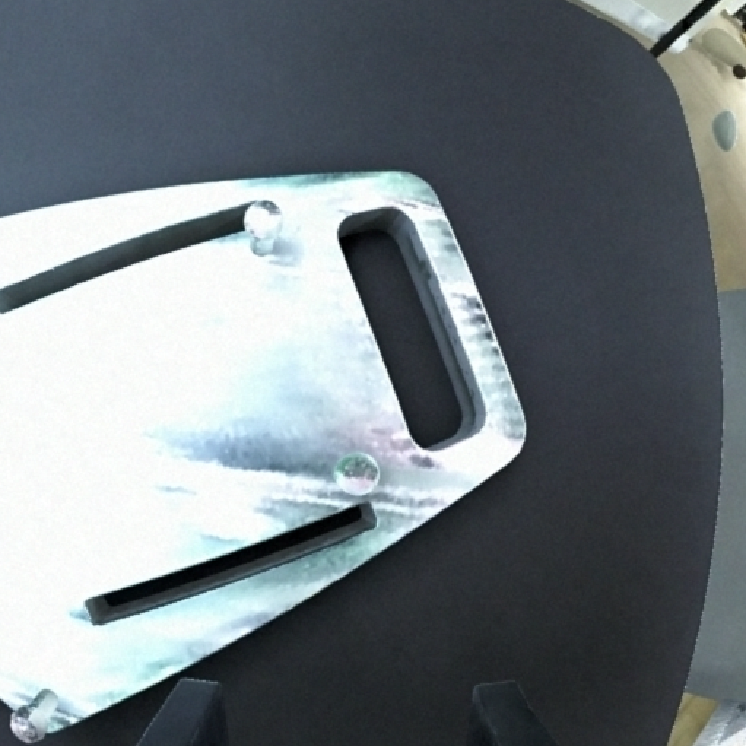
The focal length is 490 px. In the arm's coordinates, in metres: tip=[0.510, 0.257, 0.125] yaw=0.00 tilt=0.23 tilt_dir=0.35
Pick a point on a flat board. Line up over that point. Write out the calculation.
Flat board: at (205, 454)
Where the gripper would land: (293, 589)
Error right in the image ≈ -0.030 m
Error up in the image ≈ 0.049 m
Image right, in the arm's axes = (cos(yaw), sin(yaw)) = (cos(0.00), sin(0.00)) = (1.000, 0.000)
Image up, in the arm's axes = (-sin(yaw), cos(yaw)) = (0.000, 1.000)
Move = error right · image right + error up · image up = -0.030 · (1.000, 0.000) + 0.049 · (0.000, 1.000) = (-0.030, 0.049) m
Goal = tip + move = (0.510, 0.257) + (-0.030, 0.049) = (0.480, 0.306) m
Length of the move = √((-0.030)² + 0.049²) = 0.057 m
Lined up already (within 0.02 m)? 0.057 ≥ 0.02, so no
